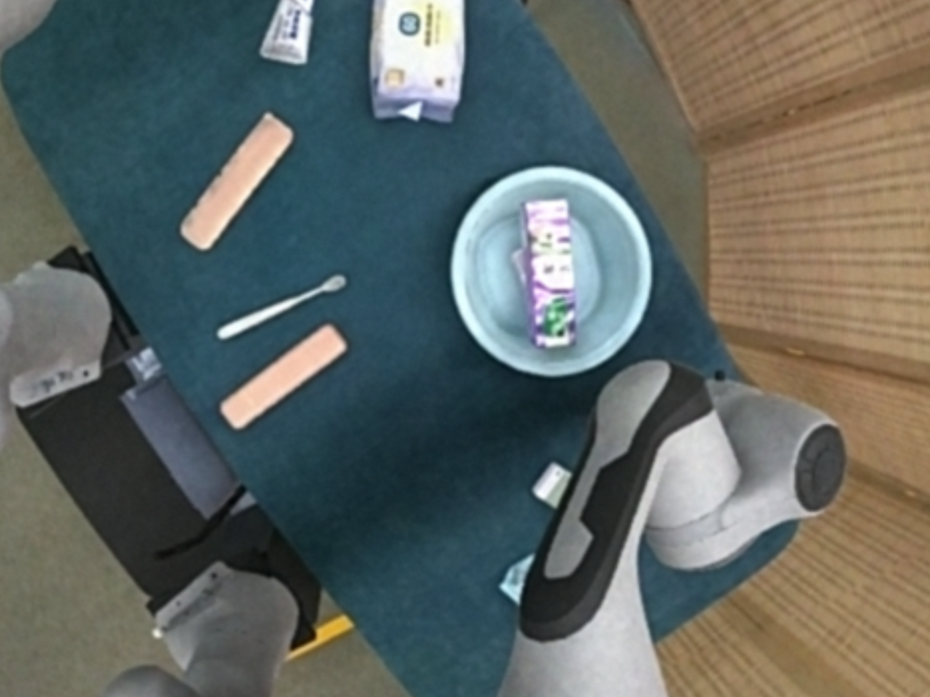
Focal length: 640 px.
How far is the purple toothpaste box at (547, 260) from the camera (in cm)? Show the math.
Real size: about 18.1 cm
Edges: (543, 201), (554, 346)
Size in pixels = sqrt((554 - 543)^2 + (346 - 201)^2) = 145 px
Distance from the camera = focal length * real size / size in pixels = 640 * 18.1 / 145 = 79.9 cm
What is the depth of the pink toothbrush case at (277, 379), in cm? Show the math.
Real size: about 19.0 cm
Edges: (227, 418), (338, 334)
Size in pixels = sqrt((338 - 227)^2 + (418 - 334)^2) = 139 px
Distance from the camera = focal length * real size / size in pixels = 640 * 19.0 / 139 = 87.5 cm
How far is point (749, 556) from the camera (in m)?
0.942
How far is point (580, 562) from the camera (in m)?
0.355
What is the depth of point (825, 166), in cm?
103.7
